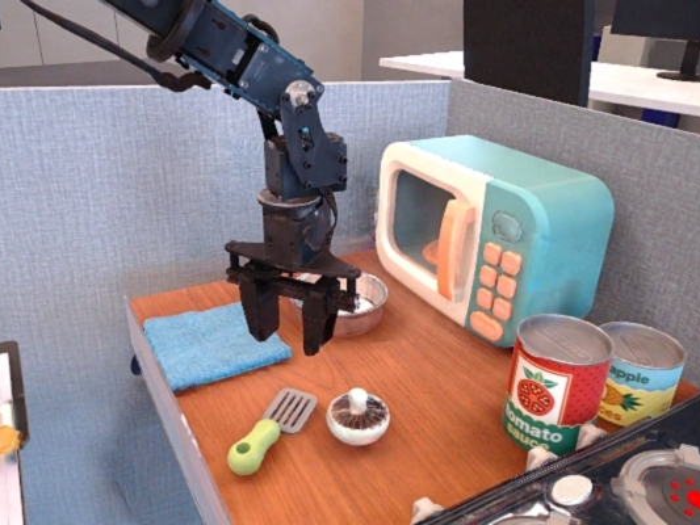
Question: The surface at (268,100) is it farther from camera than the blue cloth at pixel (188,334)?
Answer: no

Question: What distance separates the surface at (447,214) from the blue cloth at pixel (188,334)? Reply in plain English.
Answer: Looks like 258 millimetres.

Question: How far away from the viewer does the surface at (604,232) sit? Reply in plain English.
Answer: Around 526 millimetres.

